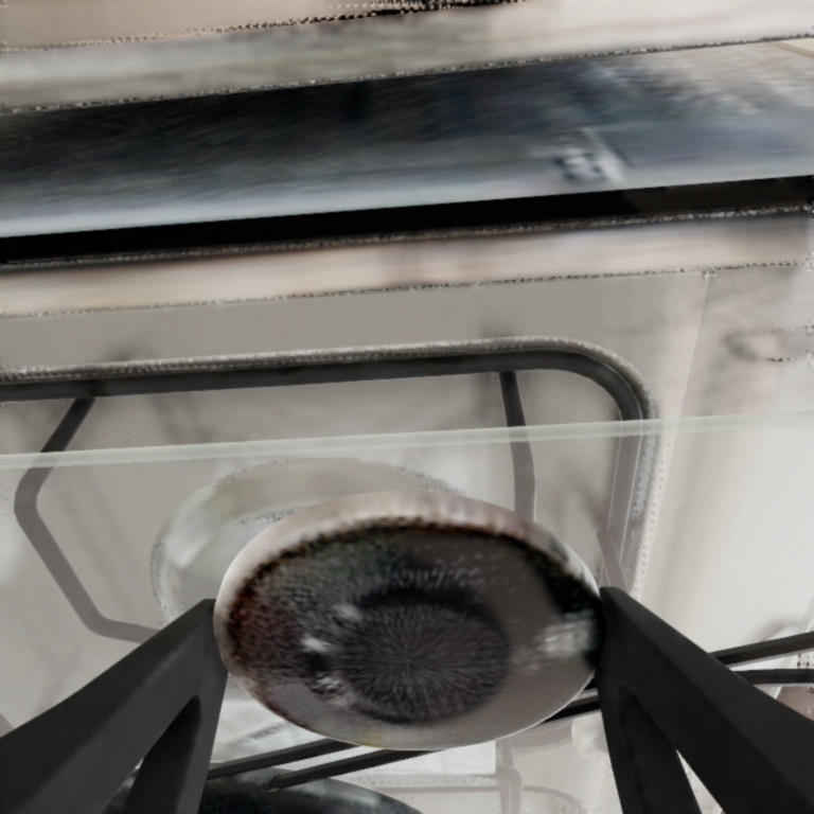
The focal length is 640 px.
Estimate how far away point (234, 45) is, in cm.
11.3
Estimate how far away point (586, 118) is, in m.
0.233
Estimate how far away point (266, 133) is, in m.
0.257
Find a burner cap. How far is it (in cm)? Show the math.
Location: (405, 652)
Endpoints: (213, 620), (605, 620)
Span in the image = 605 - 213 = 392 px
Real span ≈ 6.0 cm
Depth = focal length * real span / span in the image = 640 * 6.0 / 392 = 9.8 cm
